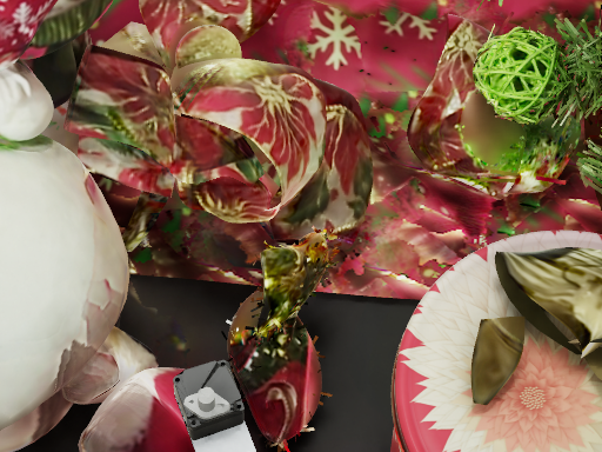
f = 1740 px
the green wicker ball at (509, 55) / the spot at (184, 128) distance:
17.6 centimetres
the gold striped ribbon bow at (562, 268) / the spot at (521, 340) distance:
3.7 centimetres
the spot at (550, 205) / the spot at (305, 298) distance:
19.3 centimetres
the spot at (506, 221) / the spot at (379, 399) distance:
13.0 centimetres
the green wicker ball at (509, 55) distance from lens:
90.7 centimetres
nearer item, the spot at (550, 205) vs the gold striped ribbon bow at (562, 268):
the gold striped ribbon bow at (562, 268)
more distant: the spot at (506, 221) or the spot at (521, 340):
the spot at (506, 221)
